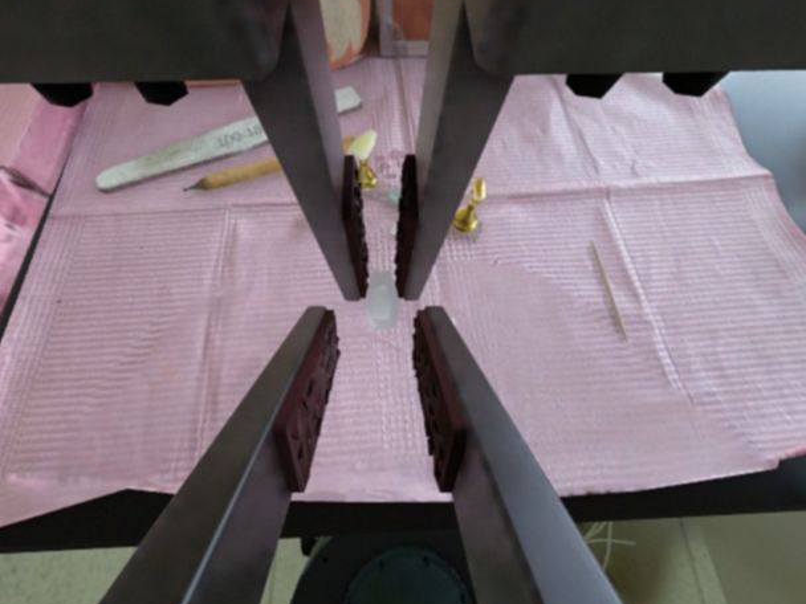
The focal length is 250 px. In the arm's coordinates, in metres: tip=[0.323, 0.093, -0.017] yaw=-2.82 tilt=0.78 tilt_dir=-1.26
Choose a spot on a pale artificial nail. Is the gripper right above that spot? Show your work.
Pale artificial nail: pixel (378, 276)
Where the gripper would land: (377, 361)
Offset right in the picture ≈ 0.001 m
Offset up in the picture ≈ 0.022 m
Picture right, in the arm's axes = (cos(yaw), sin(yaw)) = (cos(-2.82), sin(-2.82)) = (-0.949, -0.316)
Picture up, in the arm's axes = (-sin(yaw), cos(yaw)) = (0.316, -0.949)
Move = offset right * picture right + offset up * picture up = 0.001 * (-0.949, -0.316) + 0.022 * (0.316, -0.949) = (0.006, -0.021) m
Target = tip + move = (0.323, 0.093) + (0.006, -0.021) = (0.329, 0.072) m
Length of the move = sqrt(0.006^2 + (-0.021)^2) = 0.022 m
Lined up (within 0.02 m)? 0.022 >= 0.02, so no
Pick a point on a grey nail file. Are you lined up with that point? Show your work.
Grey nail file: pixel (251, 134)
Where the gripper would land: (377, 361)
Offset right in the picture ≈ -0.083 m
Offset up in the picture ≈ 0.149 m
Picture right, in the arm's axes = (cos(yaw), sin(yaw)) = (cos(-2.82), sin(-2.82)) = (-0.949, -0.316)
Picture up, in the arm's axes = (-sin(yaw), cos(yaw)) = (0.316, -0.949)
Move = offset right * picture right + offset up * picture up = -0.083 * (-0.949, -0.316) + 0.149 * (0.316, -0.949) = (0.126, -0.115) m
Target = tip + move = (0.323, 0.093) + (0.126, -0.115) = (0.449, -0.022) m
Length of the move = sqrt(0.126^2 + (-0.115)^2) = 0.171 m
Lined up (within 0.02 m)? 0.171 >= 0.02, so no
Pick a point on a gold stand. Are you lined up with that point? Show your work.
Gold stand: pixel (370, 182)
Where the gripper would land: (377, 361)
Offset right in the picture ≈ -0.004 m
Offset up in the picture ≈ 0.105 m
Picture right, in the arm's axes = (cos(yaw), sin(yaw)) = (cos(-2.82), sin(-2.82)) = (-0.949, -0.316)
Picture up, in the arm's axes = (-sin(yaw), cos(yaw)) = (0.316, -0.949)
Move = offset right * picture right + offset up * picture up = -0.004 * (-0.949, -0.316) + 0.105 * (0.316, -0.949) = (0.037, -0.098) m
Target = tip + move = (0.323, 0.093) + (0.037, -0.098) = (0.360, -0.005) m
Length of the move = sqrt(0.037^2 + (-0.098)^2) = 0.105 m
Lined up (within 0.02 m)? 0.105 >= 0.02, so no
